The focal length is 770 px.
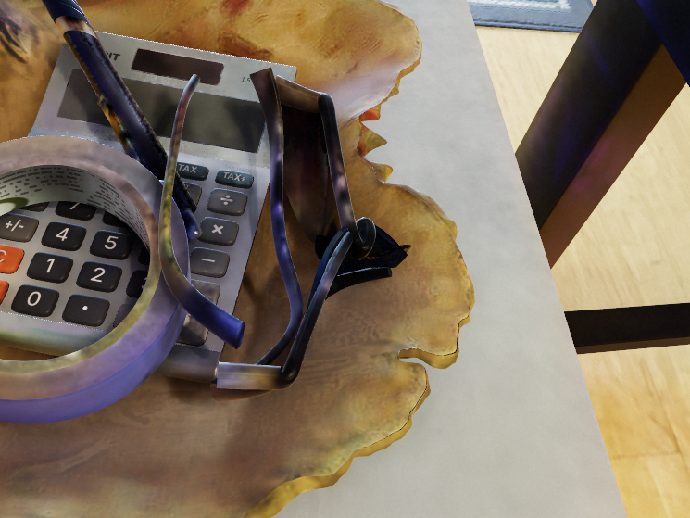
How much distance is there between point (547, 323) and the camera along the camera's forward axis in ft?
1.10

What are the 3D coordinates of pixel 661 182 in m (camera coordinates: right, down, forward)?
(0.640, -0.155, 1.551)

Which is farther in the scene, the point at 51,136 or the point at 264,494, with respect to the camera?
the point at 51,136

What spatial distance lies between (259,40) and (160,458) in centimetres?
20.1

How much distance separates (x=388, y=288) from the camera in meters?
0.28

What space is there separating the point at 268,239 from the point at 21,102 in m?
0.11

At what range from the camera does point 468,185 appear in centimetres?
37.5

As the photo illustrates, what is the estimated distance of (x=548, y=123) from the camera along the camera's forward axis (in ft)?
2.56

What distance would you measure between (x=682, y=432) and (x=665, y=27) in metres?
0.82

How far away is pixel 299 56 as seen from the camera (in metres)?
0.36

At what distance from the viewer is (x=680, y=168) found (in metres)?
1.59

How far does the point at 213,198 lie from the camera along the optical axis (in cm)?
29.6

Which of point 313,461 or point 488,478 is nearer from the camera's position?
point 313,461

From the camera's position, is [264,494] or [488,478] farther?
[488,478]

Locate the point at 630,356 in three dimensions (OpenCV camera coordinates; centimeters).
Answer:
(47.8, 16.3, 128.3)

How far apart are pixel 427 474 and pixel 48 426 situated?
0.438 ft

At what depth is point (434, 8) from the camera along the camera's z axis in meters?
0.45

